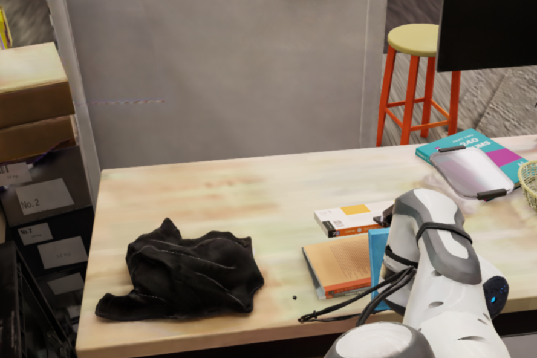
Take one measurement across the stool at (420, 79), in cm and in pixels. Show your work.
True size ≈ 51.8 cm
Edges: (417, 130), (424, 23)
Size in pixels = √((424 − 417)² + (130 − 23)²) = 107 px
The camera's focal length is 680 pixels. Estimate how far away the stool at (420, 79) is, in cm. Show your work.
Distance = focal length × true size / size in pixels = 680 × 51.8 / 107 = 329.2 cm
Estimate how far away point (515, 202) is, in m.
1.545
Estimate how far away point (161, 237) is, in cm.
138.2
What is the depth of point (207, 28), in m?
2.305
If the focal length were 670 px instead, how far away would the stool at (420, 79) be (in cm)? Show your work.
Distance = focal length × true size / size in pixels = 670 × 51.8 / 107 = 324.4 cm
